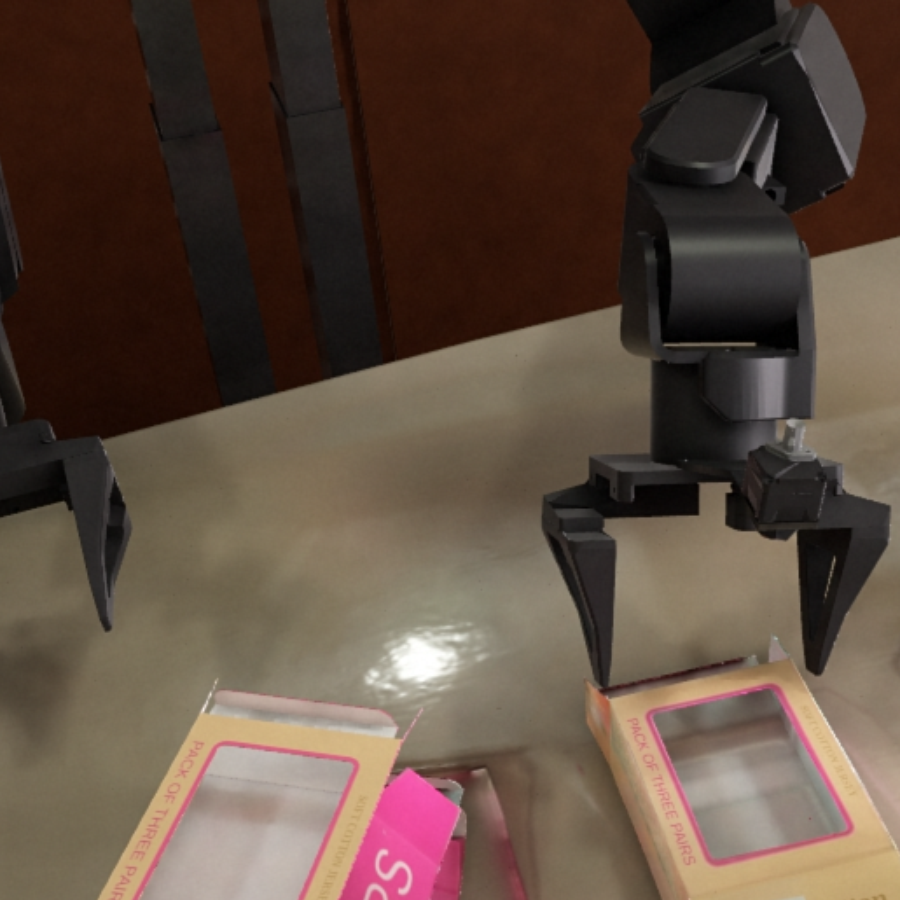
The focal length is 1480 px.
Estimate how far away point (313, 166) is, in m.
1.142
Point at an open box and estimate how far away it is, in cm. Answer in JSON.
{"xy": [787, 794], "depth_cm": 64.8}
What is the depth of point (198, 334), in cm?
204.0
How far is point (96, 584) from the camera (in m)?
0.689
